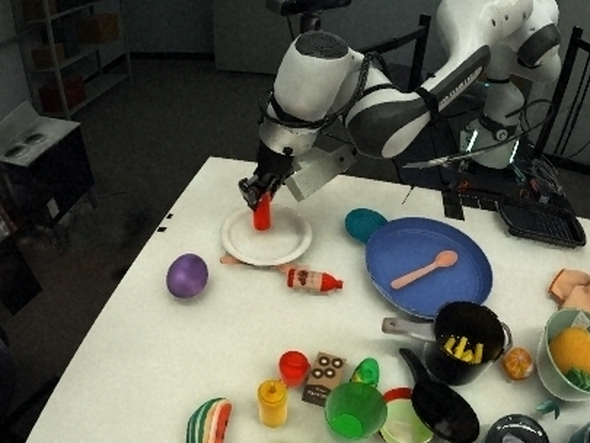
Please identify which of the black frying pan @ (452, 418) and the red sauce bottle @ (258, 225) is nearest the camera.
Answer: the black frying pan
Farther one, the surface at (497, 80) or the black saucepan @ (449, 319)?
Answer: the surface at (497, 80)
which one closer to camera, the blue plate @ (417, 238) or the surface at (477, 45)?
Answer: the surface at (477, 45)
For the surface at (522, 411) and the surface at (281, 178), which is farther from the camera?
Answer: the surface at (281, 178)
